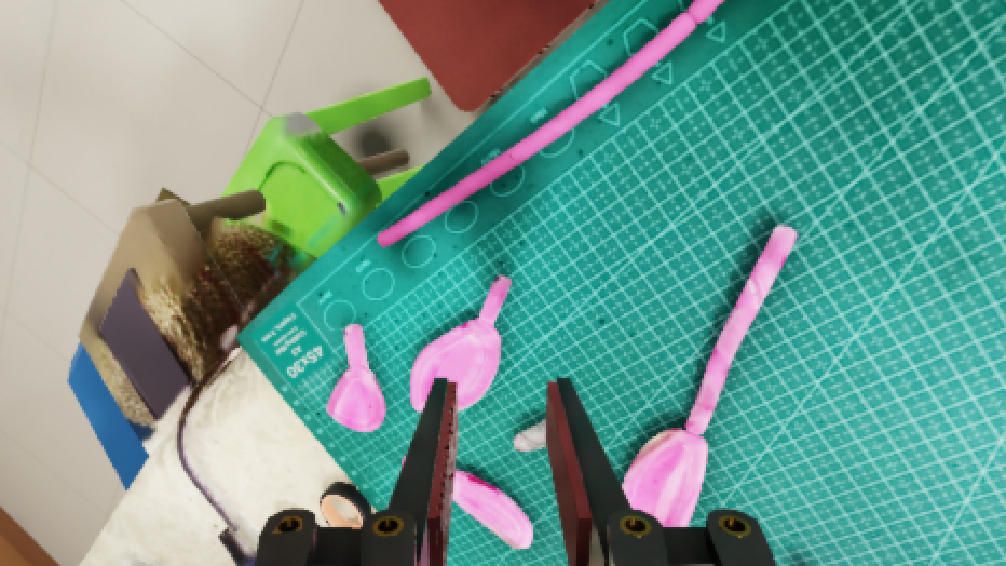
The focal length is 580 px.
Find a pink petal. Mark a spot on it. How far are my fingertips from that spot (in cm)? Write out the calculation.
Where the fingertips would meet: pixel (502, 413), depth ≈ 19.2 cm
Pink petal: pixel (456, 351), depth ≈ 26.2 cm
Ahead = object depth − fingertip depth = 26.2 − 19.2 = 7.0 cm
Right of the fingertips ≈ -1.9 cm
Down from the fingertips ≈ -1.6 cm
Straight-line distance = √(ahead² + right² + down²) = √(7.0² + (-1.9)² + (-1.6)²) = 7.4 cm
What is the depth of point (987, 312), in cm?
19.6
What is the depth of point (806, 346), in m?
0.219
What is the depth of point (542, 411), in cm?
26.8
